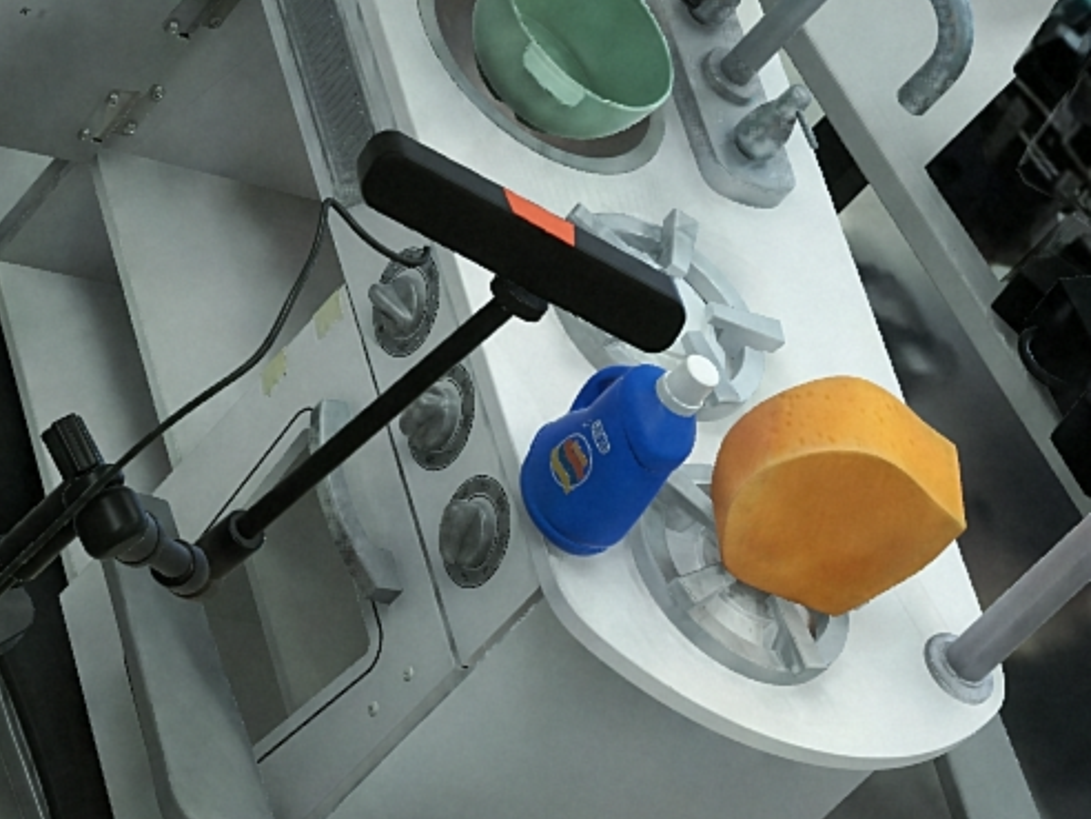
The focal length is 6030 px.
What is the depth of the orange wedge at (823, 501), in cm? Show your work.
True span ≈ 12.2 cm
Edges: (742, 583), (913, 412)
Span in the image = √((913 - 742)² + (583 - 412)²) = 242 px
Distance from the camera = focal length × true span / span in the image = 6030 × 12.2 / 242 = 304.0 cm
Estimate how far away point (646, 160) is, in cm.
329.3
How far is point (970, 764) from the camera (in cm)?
353.9
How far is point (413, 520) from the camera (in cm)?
314.5
